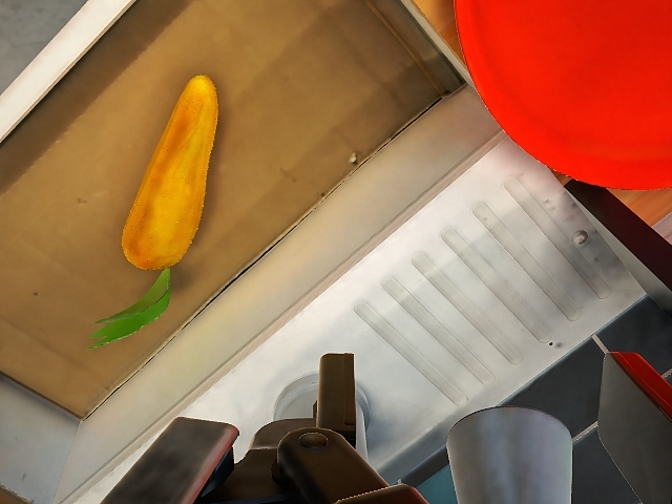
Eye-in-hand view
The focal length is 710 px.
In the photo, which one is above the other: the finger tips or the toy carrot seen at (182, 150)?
The toy carrot seen at (182, 150) appears above the finger tips in the photo.
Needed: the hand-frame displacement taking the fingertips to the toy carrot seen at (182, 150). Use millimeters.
Go 113 millimeters left, 29 millimeters up and 210 millimeters forward.
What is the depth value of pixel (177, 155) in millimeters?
364 millimeters from the camera.
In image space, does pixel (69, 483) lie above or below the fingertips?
In the picture, pixel (69, 483) is below the fingertips.
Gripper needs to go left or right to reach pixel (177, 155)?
I'd say left.
